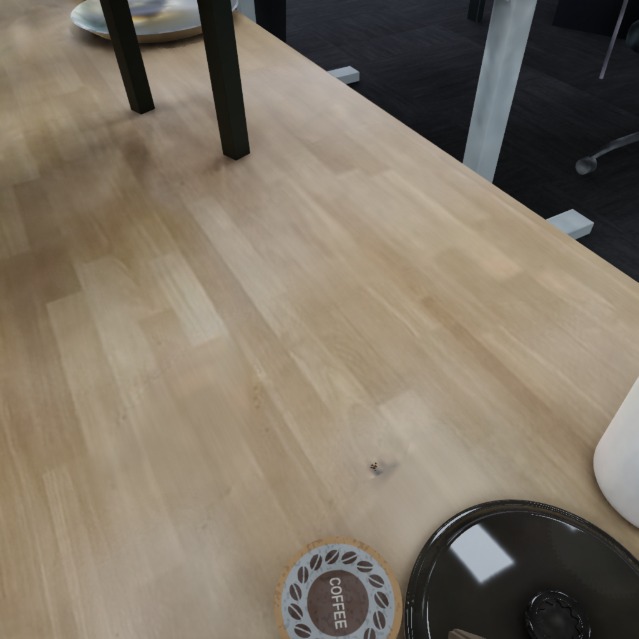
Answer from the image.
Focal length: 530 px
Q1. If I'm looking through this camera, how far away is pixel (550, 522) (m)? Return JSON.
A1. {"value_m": 0.261}

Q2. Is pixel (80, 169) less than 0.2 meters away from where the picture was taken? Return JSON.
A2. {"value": false}

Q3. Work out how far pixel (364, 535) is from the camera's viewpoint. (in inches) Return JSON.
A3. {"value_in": 10.6}

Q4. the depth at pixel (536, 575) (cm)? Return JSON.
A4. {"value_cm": 24.3}

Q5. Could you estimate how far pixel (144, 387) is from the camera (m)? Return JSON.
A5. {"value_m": 0.338}

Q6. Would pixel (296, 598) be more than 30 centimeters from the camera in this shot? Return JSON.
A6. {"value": false}

